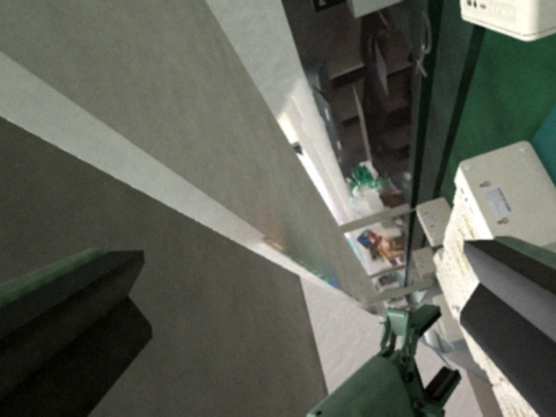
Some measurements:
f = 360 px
Tell me how far the end effector's fingertips are from pixel (514, 194).
Answer: The gap is 44.0 centimetres.
How far ahead of the fingertips, in the direction they point, is pixel (517, 1)?
Answer: Approximately 21.8 centimetres.
quick check: pixel (517, 1) left or right of the tool tip
Answer: Right.
